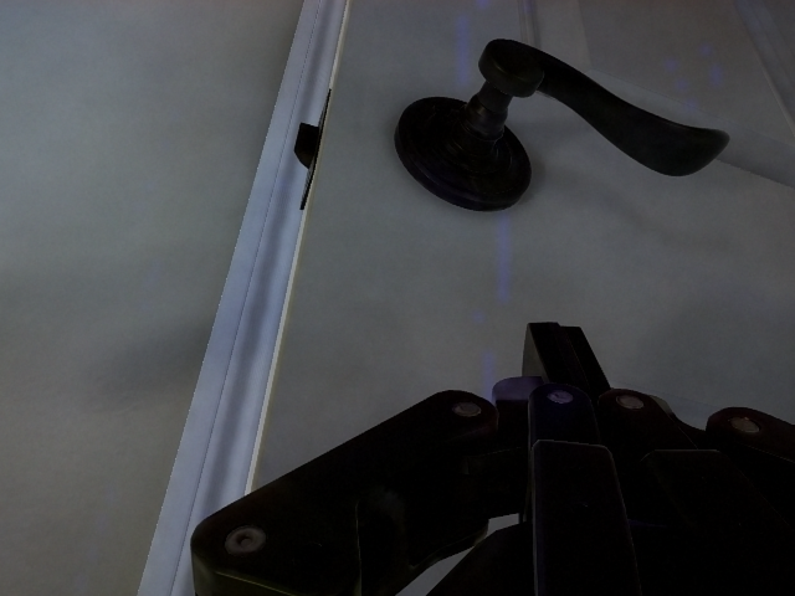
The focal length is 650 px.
<question>I'd like the distance from the camera to point <108, 530>.</question>
<answer>around 428 millimeters</answer>
<question>How far is point <719, 368> from my fingertips?</question>
<answer>around 143 millimeters</answer>
<question>In the direction the gripper is pointing, how far off is point <266, 364>?</question>
<answer>around 287 millimeters</answer>
<question>Is the tool tip left of point <266, 364>?</question>
<answer>no</answer>
<question>Is point <108, 530> on the left or right of the gripper as seen in the photo?</question>
<answer>left</answer>
